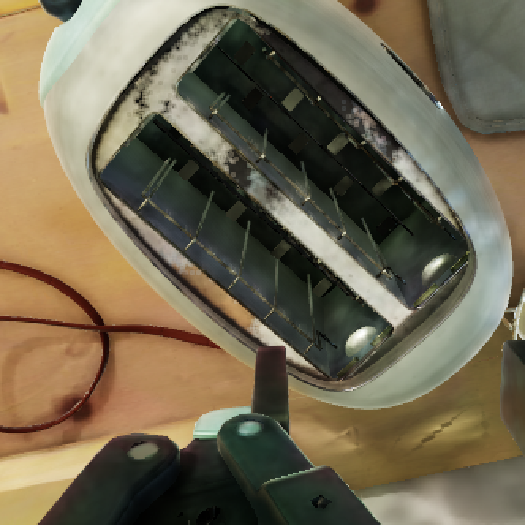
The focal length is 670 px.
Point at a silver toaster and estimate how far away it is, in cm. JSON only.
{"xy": [241, 75], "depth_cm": 38.2}
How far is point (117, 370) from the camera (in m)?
0.509
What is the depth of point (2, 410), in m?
0.518
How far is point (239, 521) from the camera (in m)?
0.120
